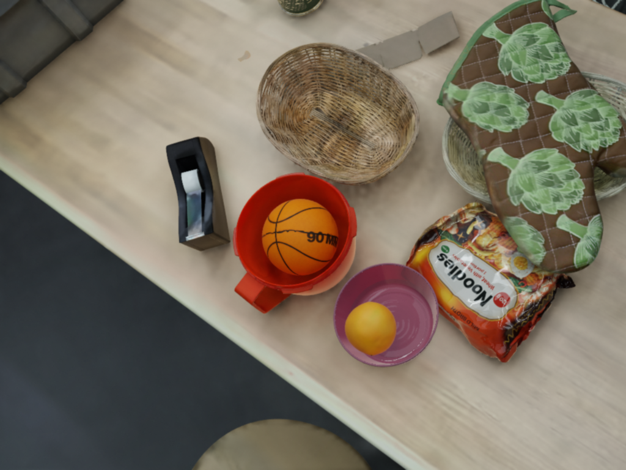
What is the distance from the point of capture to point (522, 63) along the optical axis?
1.02 metres

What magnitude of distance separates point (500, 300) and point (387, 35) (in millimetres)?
405

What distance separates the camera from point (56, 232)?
2.47m

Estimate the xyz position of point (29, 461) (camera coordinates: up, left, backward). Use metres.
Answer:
(-0.557, 0.699, -2.245)

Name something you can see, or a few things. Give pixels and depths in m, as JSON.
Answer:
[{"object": "black tape dispenser", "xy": [194, 228], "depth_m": 1.096}, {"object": "wicker basket", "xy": [406, 128], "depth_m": 1.101}, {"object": "orange mini basketball", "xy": [307, 250], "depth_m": 1.028}, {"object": "orange fruit", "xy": [373, 319], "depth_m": 0.997}, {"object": "cardboard strip", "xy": [435, 36], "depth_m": 1.159}]

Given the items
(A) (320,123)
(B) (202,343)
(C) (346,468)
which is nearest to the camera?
(A) (320,123)

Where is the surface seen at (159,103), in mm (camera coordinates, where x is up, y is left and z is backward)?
(180, 210, -1253)

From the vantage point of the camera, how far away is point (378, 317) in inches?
39.30

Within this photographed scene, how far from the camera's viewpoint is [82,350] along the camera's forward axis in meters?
2.31

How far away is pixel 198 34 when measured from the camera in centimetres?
127.7

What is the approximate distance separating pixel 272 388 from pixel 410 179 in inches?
44.52

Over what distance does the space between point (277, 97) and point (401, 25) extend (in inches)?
7.49

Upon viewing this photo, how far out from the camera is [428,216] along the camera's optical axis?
1084 millimetres

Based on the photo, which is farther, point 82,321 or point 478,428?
point 82,321

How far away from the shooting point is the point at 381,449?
39.51 inches

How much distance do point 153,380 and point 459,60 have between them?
1418mm

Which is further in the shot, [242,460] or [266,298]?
[242,460]

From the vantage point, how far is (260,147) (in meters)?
1.18
